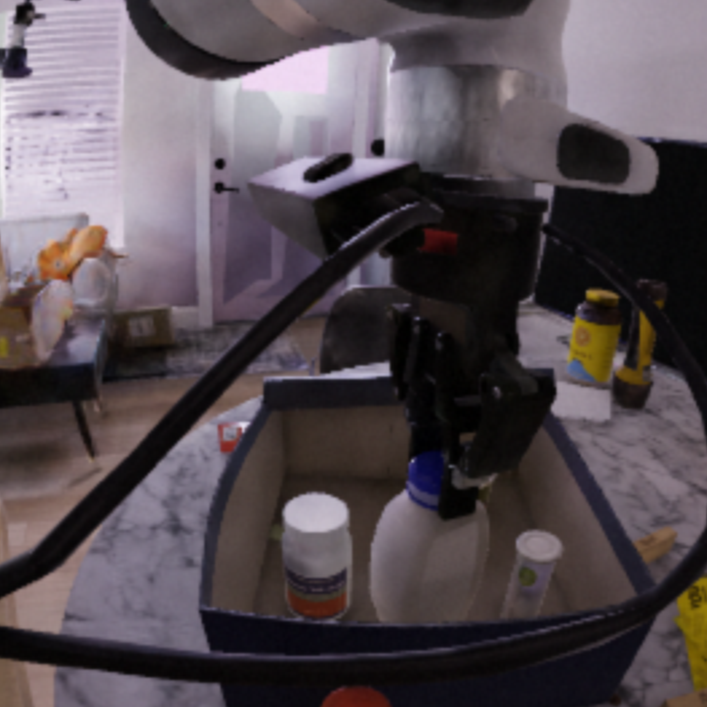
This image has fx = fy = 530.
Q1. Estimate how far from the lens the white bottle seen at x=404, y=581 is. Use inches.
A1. around 11.3 inches

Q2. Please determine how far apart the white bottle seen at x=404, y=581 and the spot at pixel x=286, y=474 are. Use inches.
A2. around 12.0 inches

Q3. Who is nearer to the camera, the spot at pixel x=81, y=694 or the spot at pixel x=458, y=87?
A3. the spot at pixel x=458, y=87

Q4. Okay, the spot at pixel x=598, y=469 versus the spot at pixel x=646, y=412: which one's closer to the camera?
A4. the spot at pixel x=598, y=469

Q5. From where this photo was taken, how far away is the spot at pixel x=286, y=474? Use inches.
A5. around 22.6 inches

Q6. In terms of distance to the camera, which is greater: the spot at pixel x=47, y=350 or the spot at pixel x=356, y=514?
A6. the spot at pixel x=47, y=350

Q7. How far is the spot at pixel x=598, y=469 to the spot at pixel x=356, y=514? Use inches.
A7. around 12.2 inches

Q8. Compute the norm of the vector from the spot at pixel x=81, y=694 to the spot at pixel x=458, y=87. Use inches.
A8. around 17.2 inches

